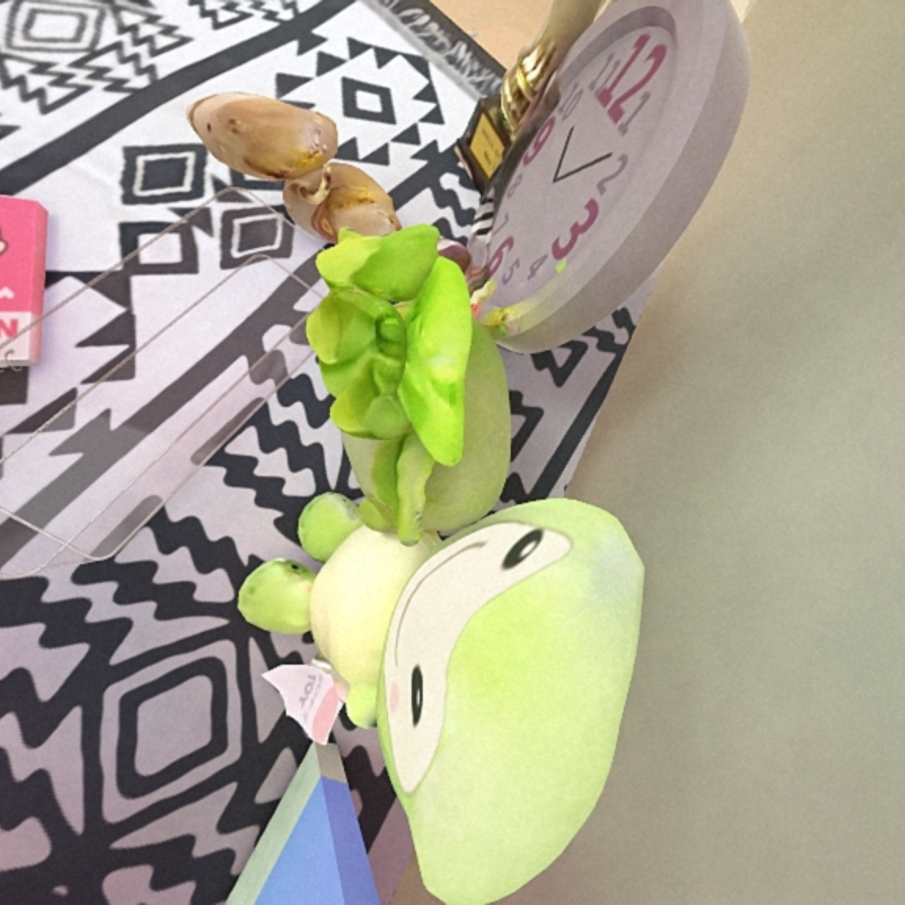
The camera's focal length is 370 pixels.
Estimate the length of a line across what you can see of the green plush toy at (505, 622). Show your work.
True size ≈ 15.9 cm
Edges: (375, 727), (623, 528)
Size in the image = √((623 − 375)² + (727 − 528)²) = 318 px
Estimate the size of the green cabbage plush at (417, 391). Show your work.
True size ≈ 17.3 cm
Edges: (370, 235), (458, 527)
Size in the image = √((458 − 370)² + (527 − 235)²) = 305 px
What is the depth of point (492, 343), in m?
0.267
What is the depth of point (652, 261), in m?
0.211
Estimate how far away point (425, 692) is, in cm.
14.9
